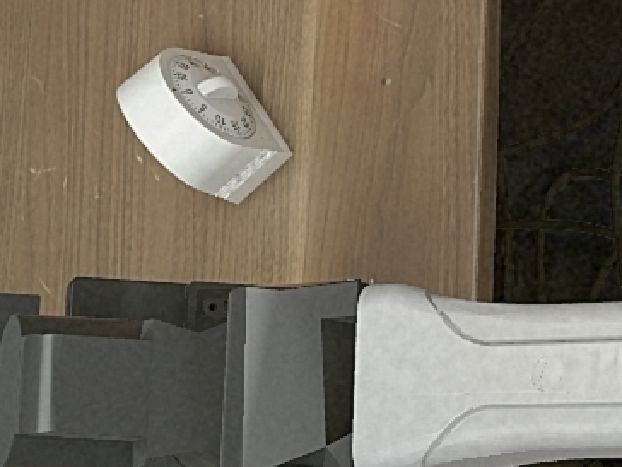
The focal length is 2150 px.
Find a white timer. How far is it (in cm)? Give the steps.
Pixel: (243, 151)
Endpoints: (153, 59), (256, 188)
Span in pixels = √((256 - 153)² + (188 - 59)²) = 165 px
Physical span ≈ 10.1 cm
Depth = focal length × physical span / span in pixels = 2150 × 10.1 / 165 = 131.6 cm
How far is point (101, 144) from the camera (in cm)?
131.6
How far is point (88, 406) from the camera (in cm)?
76.3
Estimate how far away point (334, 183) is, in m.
1.245
